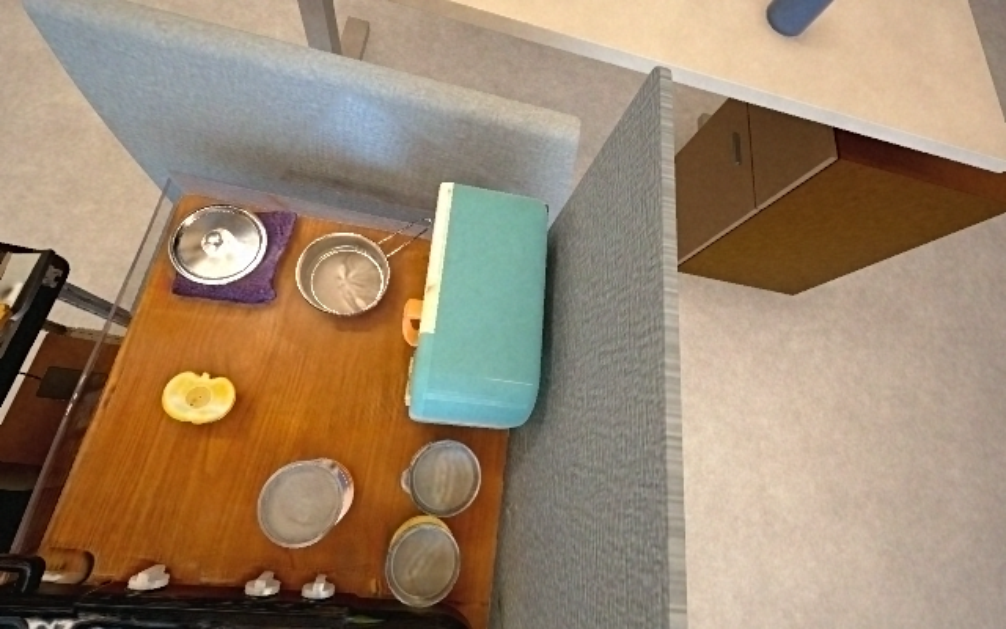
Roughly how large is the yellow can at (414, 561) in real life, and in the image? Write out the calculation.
True size ~ 6.7 cm
Endpoints: (386, 561), (460, 561)
Apparent size = 460 - 386 = 74 px
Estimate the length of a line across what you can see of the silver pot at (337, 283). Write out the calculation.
True size ~ 8.4 cm
Endpoints: (361, 234), (372, 306)
Apparent size = sqrt((372 - 361)**2 + (306 - 234)**2) = 73 px
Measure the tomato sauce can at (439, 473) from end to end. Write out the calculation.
True size ~ 6.7 cm
Endpoints: (417, 451), (469, 503)
Apparent size = sqrt((469 - 417)**2 + (503 - 451)**2) = 74 px
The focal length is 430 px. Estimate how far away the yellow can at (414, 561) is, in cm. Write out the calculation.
Depth = focal length * true size / apparent size = 430 * 6.7 / 74 = 38.9 cm
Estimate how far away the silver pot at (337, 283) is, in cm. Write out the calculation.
Depth = focal length * true size / apparent size = 430 * 8.4 / 73 = 49.5 cm
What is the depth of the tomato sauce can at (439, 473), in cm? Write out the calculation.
Depth = focal length * true size / apparent size = 430 * 6.7 / 74 = 38.9 cm
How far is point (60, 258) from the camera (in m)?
0.492
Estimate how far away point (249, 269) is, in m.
0.470
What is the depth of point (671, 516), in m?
0.189
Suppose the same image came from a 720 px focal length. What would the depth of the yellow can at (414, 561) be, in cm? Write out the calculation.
Depth = focal length * true size / apparent size = 720 * 6.7 / 74 = 65.2 cm
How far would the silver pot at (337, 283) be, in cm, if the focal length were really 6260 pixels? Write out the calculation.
Depth = focal length * true size / apparent size = 6260 * 8.4 / 73 = 720.3 cm
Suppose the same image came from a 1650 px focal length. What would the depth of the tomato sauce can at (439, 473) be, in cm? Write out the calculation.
Depth = focal length * true size / apparent size = 1650 * 6.7 / 74 = 149.4 cm
